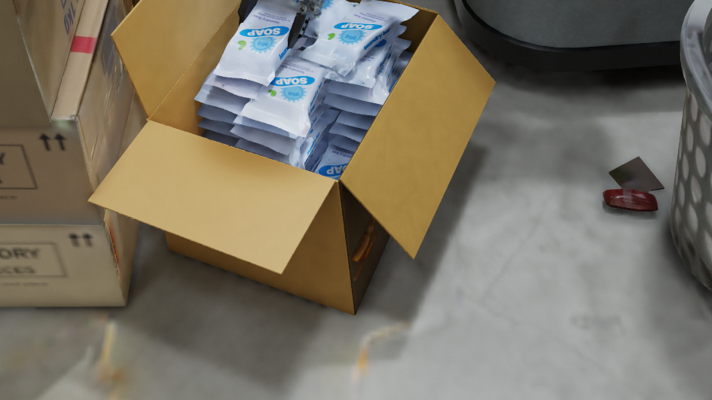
spatial distance the open brown cardboard box seen at (441, 108) to the spot at pixel (383, 119):
0.12m.
the open brown cardboard box seen at (441, 108) z-depth:
1.36m.
depth reading for the white soap packet seen at (268, 35):
1.35m.
the spot at pixel (383, 119) camera range:
1.28m.
dist the spot at pixel (272, 254) to the white soap packet seen at (268, 35):
0.34m.
